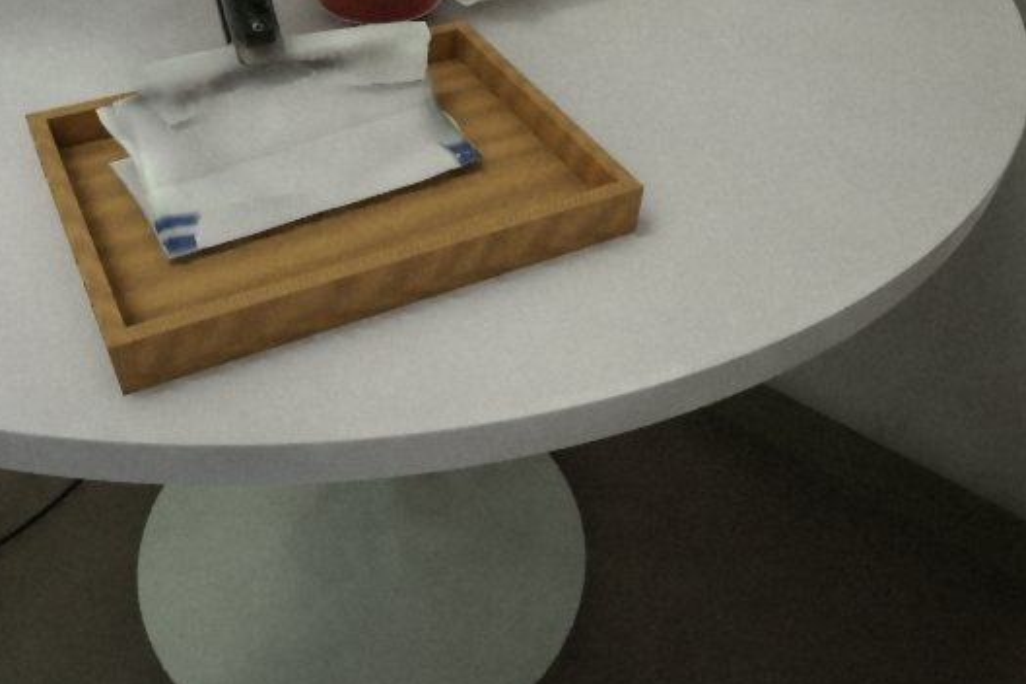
1. How far away does the white folded cloth sit from the point where this was shot (inches)? Number only.
17.0
2. Tell me the actual length of the white folded cloth. Use inches. Number only.
6.1
